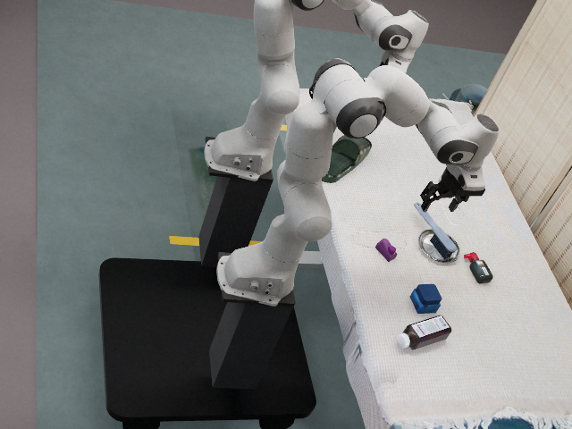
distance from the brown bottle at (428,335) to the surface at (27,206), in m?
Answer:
~1.75 meters
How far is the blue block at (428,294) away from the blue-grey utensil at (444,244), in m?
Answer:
~0.25 meters
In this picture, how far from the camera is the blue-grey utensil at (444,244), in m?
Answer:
~2.71 meters
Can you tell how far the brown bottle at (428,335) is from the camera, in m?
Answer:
~2.41 meters
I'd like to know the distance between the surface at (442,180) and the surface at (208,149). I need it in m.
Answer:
~0.78 meters
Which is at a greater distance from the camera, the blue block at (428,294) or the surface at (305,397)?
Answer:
The surface at (305,397)
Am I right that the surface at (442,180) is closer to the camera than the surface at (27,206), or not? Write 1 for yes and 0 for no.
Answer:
1
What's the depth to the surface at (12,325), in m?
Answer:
~2.98 meters
